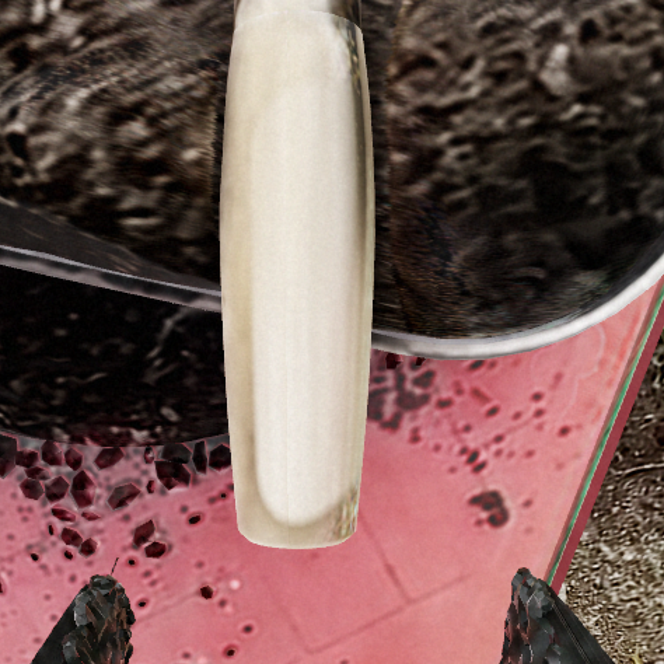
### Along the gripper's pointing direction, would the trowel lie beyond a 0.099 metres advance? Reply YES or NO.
NO

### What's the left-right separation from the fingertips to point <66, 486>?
Left 0.08 metres

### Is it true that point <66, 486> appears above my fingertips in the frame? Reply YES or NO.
YES

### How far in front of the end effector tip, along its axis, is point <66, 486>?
0.12 metres

